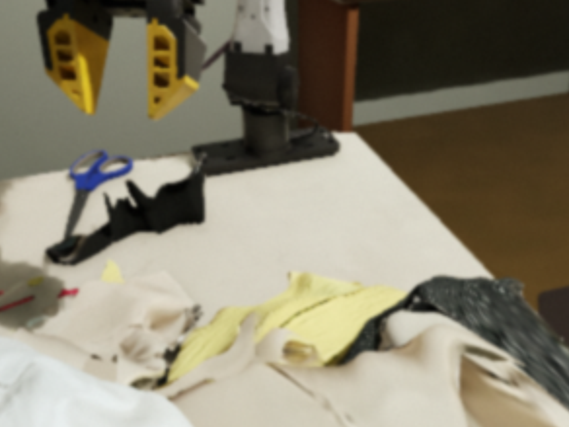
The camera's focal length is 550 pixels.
Of pixel 359,424 and the black fabric scrap seen at 184,194, the lower depth value goes to pixel 359,424.
In this image, the depth of the blue handled scissors seen at 86,178 is roughly 70.7 cm.
Pixel 20,310 has a depth from the camera of 51.6 cm.
Relative to the camera, pixel 365,264 sits at a depth of 57.1 cm.
Given pixel 71,119 and pixel 110,240, the farther one from the lens is pixel 71,119.
The 3D distance between the black fabric scrap seen at 184,194 and pixel 349,223 comes to 19.0 cm.
